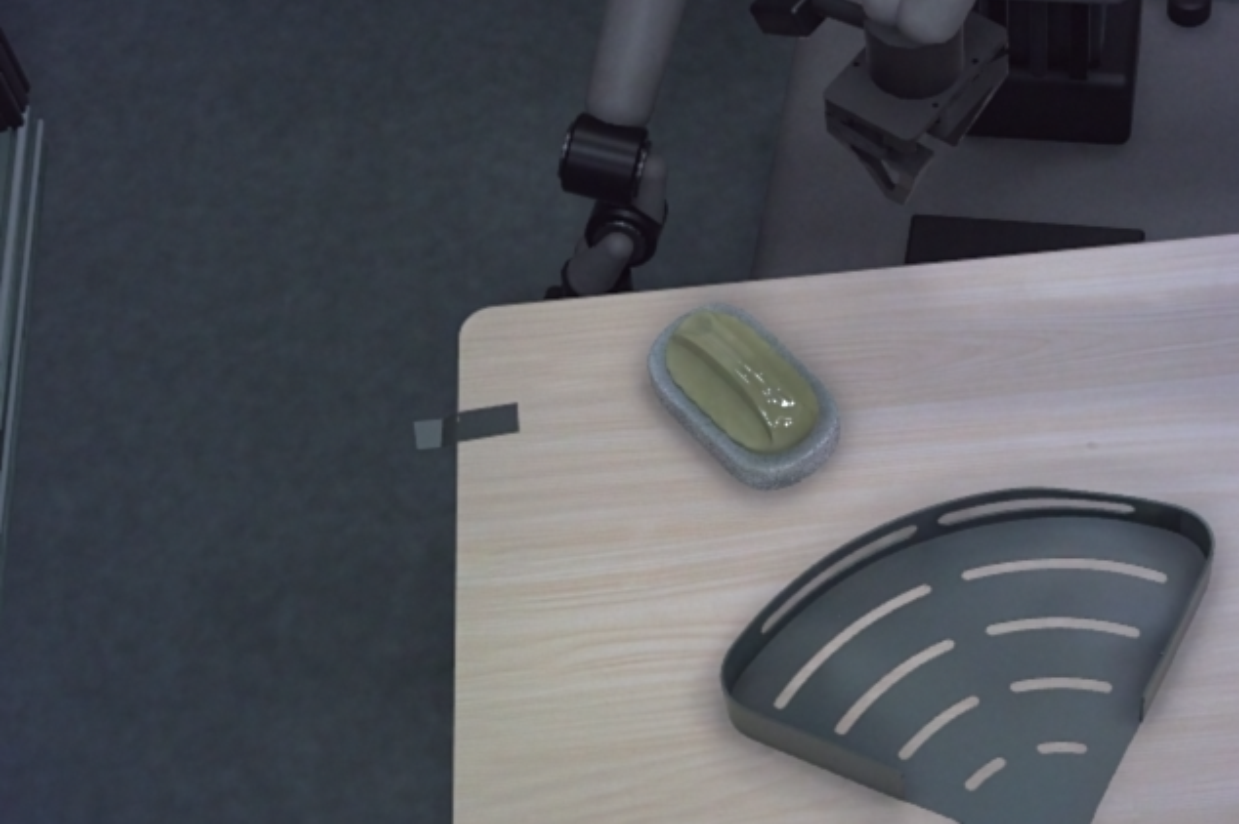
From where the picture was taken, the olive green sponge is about 5 feet away.
